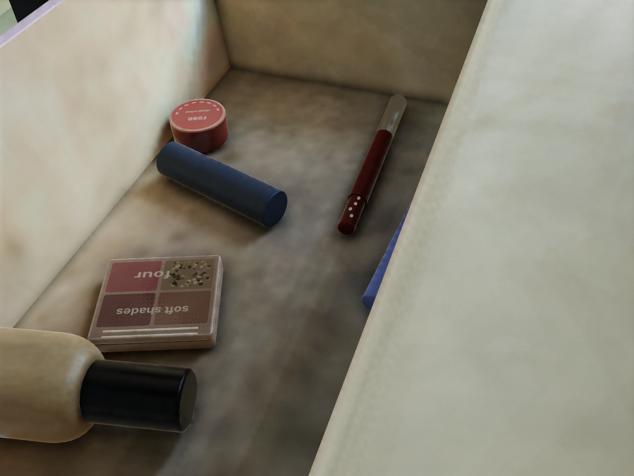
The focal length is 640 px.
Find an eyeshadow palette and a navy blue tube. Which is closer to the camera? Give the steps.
Eyeshadow palette: pixel (126, 306), depth ≈ 31.7 cm
Navy blue tube: pixel (176, 163), depth ≈ 38.0 cm
Depths: 31.7 < 38.0
Closer to the camera: eyeshadow palette
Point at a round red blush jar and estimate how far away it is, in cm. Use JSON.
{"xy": [222, 137], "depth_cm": 41.8}
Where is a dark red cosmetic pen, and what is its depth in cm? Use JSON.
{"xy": [386, 138], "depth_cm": 40.3}
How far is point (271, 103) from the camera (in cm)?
45.4
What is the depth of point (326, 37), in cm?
44.3
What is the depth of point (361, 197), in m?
0.367
